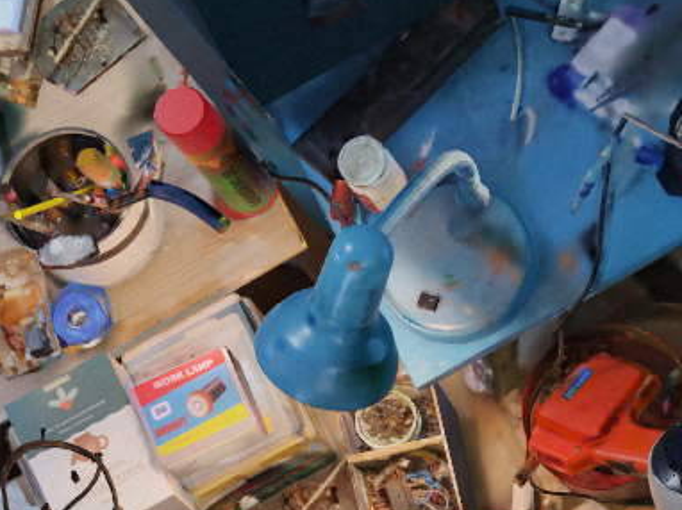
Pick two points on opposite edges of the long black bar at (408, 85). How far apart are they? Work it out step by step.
Physical size ≈ 5.6 cm
Edges: (382, 57), (425, 103)
Size in pixels = sqrt((425 - 382)^2 + (103 - 57)^2) = 63 px
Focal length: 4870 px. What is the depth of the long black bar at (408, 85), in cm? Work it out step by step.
Depth = focal length * physical size / size in pixels = 4870 * 5.6 / 63 = 432.9 cm
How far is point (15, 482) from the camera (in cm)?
453.3
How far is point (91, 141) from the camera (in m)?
4.41
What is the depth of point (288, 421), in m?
4.32
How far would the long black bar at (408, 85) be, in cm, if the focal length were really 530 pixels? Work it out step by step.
Depth = focal length * physical size / size in pixels = 530 * 5.6 / 63 = 47.1 cm
